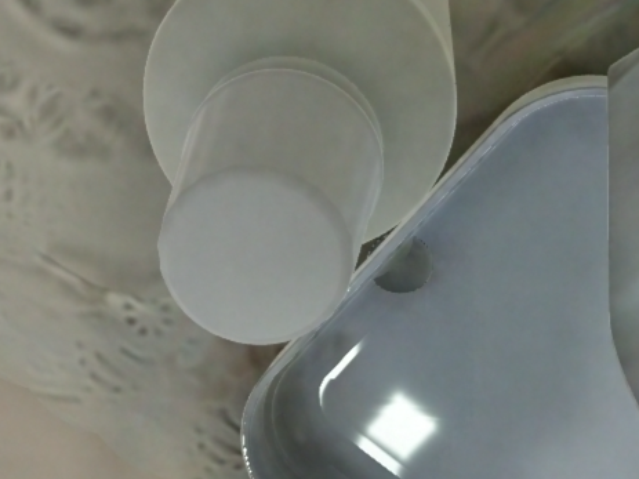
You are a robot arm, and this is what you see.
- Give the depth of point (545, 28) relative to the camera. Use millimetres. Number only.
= 245
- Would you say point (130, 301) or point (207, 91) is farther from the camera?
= point (130, 301)
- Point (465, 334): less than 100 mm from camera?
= no
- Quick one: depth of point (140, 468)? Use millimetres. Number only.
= 289
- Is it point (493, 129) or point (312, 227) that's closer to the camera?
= point (312, 227)
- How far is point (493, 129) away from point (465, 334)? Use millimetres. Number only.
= 57
